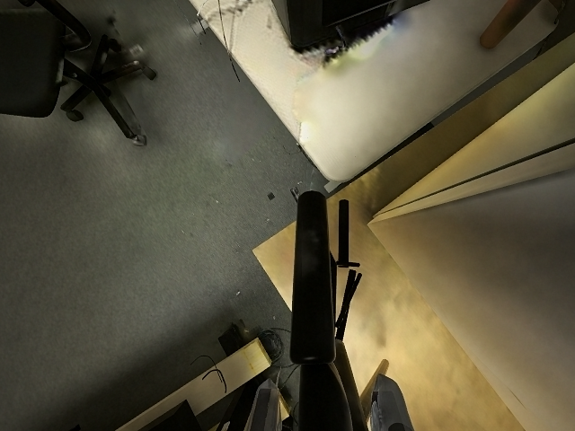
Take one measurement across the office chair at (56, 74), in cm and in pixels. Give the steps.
Actual span ≈ 38.2 cm
Edge pixels: (48, 115), (70, 13)
Span in the image = sqrt((70 - 48)^2 + (115 - 13)^2) = 104 px
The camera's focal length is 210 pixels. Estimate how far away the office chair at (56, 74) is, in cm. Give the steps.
Distance = focal length * actual span / span in the image = 210 * 38.2 / 104 = 77.1 cm
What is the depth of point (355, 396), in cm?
9.9
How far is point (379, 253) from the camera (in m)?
0.314
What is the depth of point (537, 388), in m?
0.151
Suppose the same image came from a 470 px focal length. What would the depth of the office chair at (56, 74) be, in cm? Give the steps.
Distance = focal length * actual span / span in the image = 470 * 38.2 / 104 = 172.6 cm
